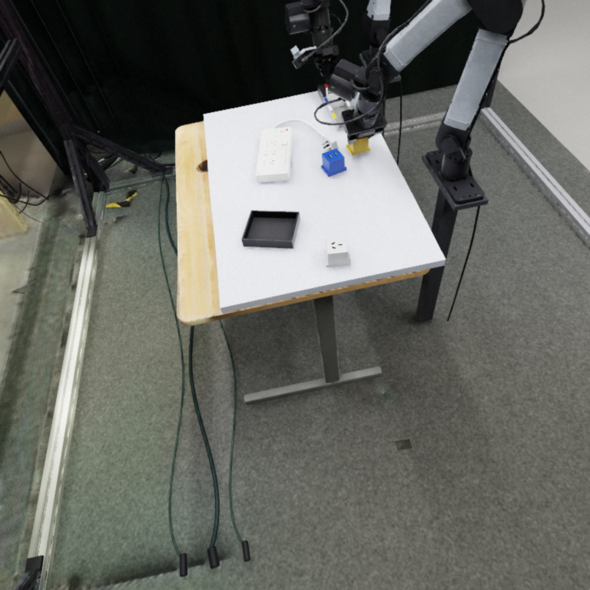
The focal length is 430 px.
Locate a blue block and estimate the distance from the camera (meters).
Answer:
(336, 157), 1.101 meters

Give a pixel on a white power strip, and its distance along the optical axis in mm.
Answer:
(273,158), 1162 mm

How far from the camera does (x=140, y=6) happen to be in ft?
6.05

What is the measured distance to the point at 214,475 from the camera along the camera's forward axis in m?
1.28

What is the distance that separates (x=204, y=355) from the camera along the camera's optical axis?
155.4 cm

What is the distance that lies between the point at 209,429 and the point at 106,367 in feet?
1.59

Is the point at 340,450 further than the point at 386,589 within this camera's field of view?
Yes

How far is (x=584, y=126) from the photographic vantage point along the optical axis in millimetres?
2092

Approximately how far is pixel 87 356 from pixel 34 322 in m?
0.34

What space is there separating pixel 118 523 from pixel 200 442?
308mm

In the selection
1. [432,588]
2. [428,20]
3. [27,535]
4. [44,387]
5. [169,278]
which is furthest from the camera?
[169,278]

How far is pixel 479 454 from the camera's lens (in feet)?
4.06

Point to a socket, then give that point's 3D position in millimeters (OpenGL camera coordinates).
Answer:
(341, 254), at (98, 85, -906)

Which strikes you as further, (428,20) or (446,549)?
(446,549)

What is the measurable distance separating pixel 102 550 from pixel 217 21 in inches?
83.61

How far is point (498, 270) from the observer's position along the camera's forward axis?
64.04 inches

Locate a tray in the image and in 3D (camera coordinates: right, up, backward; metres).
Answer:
(267, 234), at (-0.065, 0.143, -1.018)

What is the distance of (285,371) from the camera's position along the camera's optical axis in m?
1.48

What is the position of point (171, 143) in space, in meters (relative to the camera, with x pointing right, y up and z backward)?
(-0.673, 0.828, -2.343)

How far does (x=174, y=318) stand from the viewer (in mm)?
1672

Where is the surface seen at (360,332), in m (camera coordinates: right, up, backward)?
(0.235, -0.133, -1.534)
